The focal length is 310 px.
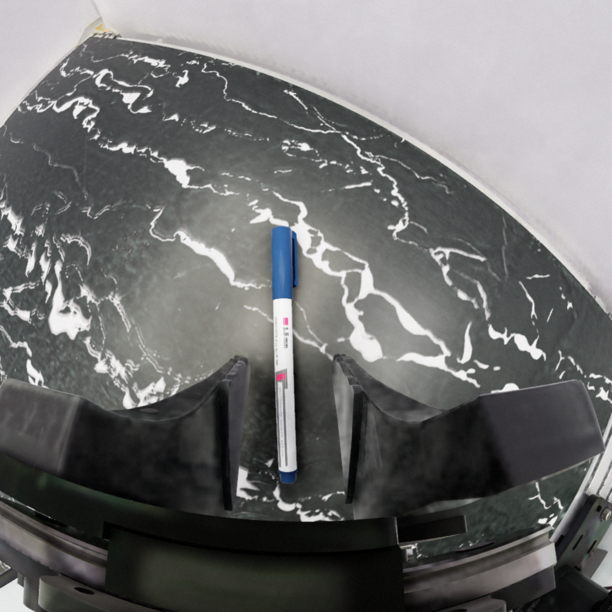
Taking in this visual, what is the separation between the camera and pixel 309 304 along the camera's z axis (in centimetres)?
17.0

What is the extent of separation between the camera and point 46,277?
0.165m

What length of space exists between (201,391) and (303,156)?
0.160m

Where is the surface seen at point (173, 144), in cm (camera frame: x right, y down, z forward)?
(-9.5, -11.5, 18.4)

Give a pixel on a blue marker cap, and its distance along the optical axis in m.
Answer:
[285,282], 0.160 m

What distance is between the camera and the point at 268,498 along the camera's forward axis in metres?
0.151

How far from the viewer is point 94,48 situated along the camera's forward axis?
208 millimetres

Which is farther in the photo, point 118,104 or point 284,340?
point 118,104

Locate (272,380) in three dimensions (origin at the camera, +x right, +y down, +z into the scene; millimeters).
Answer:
(-18, 40, 163)

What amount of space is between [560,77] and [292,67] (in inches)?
7.74

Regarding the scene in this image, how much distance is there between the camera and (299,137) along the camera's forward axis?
7.39 inches

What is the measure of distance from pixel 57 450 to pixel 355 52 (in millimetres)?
237

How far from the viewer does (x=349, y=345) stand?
0.549ft

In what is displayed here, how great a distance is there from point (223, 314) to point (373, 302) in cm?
8.5

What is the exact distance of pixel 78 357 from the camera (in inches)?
6.23

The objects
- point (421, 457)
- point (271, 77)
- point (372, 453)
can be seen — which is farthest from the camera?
point (271, 77)

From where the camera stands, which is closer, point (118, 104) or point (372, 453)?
point (372, 453)

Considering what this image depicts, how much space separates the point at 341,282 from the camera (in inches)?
6.80
